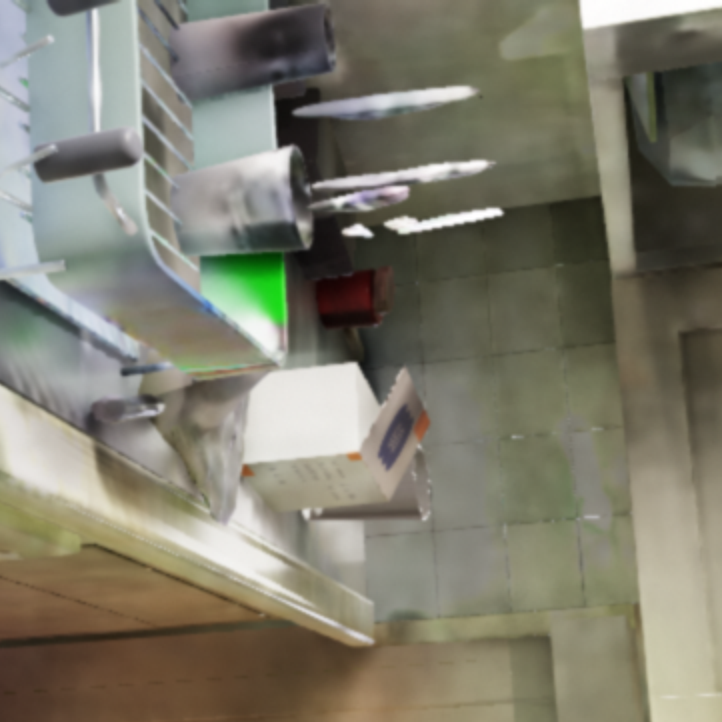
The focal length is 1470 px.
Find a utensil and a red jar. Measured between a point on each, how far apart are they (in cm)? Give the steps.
Utensil: pixel (111, 407), depth ≈ 95.6 cm
Red jar: pixel (349, 303), depth ≈ 167.6 cm
Gap in the image plane ≈ 22.6 cm
Depth gap = 167.6 - 95.6 = 72.0 cm
Distance = √(gap in the image plane² + depth gap²) = √(22.6² + 72.0²) = 75.5 cm
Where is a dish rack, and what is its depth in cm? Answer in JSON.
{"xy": [223, 325], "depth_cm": 89.8}
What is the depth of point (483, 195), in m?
1.829
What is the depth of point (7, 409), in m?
0.830
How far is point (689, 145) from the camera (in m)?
1.182
